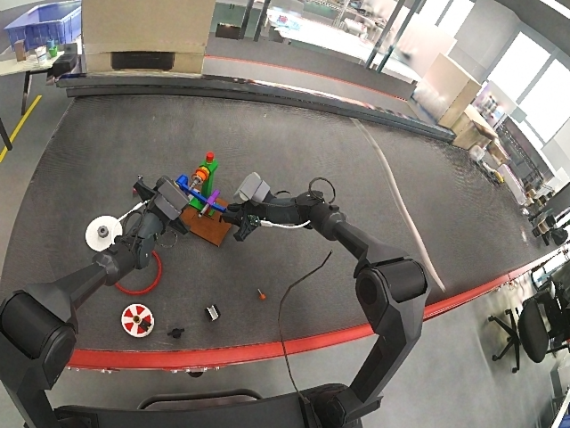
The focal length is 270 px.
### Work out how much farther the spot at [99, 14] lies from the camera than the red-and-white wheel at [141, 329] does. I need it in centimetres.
around 13.4 cm

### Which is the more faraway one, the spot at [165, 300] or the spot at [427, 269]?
the spot at [427, 269]

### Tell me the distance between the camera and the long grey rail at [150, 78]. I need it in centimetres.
around 87.3 cm

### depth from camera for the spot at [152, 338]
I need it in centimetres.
around 49.9 cm

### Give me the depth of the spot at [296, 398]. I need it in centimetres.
around 53.9 cm

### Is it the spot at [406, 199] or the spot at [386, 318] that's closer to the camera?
the spot at [386, 318]

